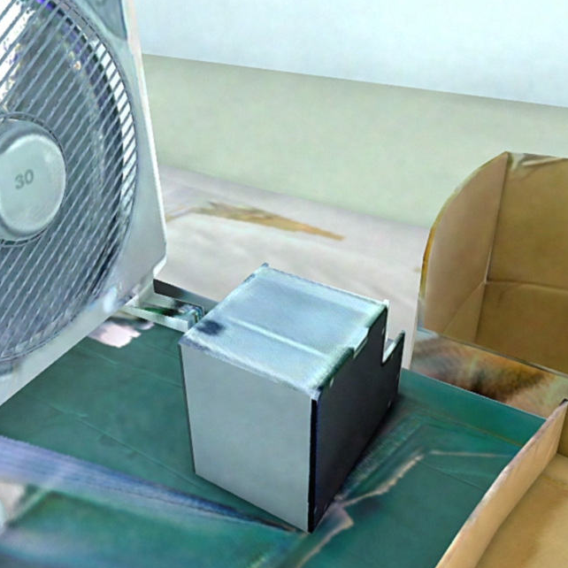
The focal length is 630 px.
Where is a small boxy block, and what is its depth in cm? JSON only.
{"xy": [305, 410], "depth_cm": 41.6}
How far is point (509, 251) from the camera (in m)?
1.079
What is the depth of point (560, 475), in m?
0.500
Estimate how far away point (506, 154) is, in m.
0.980
